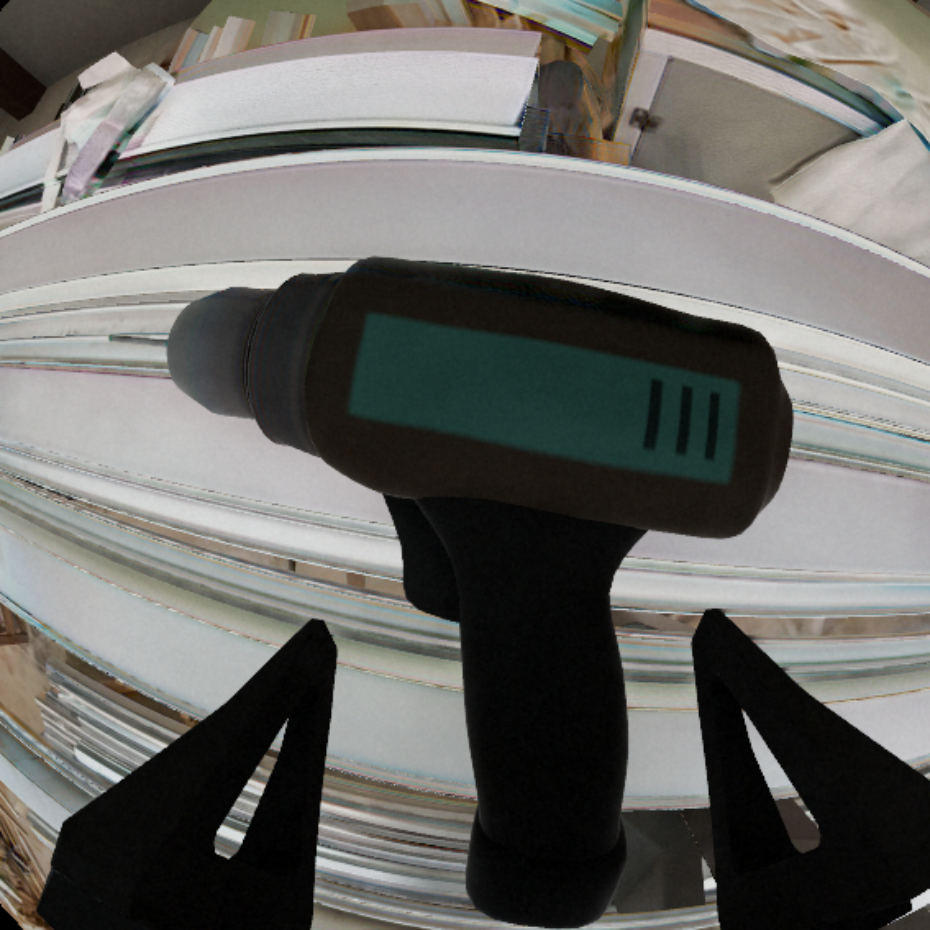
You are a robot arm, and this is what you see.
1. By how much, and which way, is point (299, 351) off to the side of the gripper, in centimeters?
4.8 to the left
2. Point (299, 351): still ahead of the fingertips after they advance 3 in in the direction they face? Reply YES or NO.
NO.
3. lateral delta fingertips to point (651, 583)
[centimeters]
5.3 to the right
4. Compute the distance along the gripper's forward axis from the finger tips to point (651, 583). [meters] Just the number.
0.052
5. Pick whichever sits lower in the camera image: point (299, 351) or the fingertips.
The fingertips.
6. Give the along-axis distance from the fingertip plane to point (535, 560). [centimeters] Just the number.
1.0
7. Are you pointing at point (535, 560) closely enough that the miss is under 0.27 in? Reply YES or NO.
NO.
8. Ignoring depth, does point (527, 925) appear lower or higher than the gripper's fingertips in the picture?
Lower.
